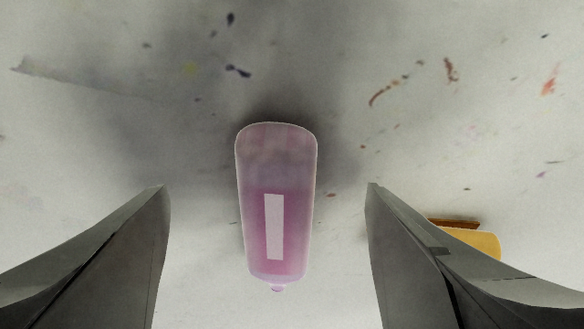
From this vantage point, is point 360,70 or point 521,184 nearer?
point 360,70

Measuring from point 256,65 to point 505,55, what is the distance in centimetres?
6.0

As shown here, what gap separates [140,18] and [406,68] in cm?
6.4

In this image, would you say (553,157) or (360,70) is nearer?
(360,70)

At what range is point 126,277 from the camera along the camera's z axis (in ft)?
0.374

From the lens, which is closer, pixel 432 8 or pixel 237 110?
pixel 432 8

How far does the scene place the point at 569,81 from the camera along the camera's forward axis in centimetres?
13.0

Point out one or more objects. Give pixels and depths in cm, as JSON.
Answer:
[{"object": "pink purple pen", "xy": [272, 231], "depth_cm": 16.3}]

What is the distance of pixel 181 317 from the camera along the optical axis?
0.274 metres

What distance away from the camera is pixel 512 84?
0.131 m

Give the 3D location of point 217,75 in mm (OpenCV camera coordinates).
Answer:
(-19, -22, 128)

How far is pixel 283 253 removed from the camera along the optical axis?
17.5 cm

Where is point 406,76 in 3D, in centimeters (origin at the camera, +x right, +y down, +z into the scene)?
(2.9, -2.2, 12.8)

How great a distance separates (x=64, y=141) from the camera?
149 mm

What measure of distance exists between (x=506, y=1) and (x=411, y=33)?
0.068 ft

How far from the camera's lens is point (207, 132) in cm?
14.6

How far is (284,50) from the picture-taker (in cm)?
12.1

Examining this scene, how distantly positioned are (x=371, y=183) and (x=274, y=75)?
42 millimetres
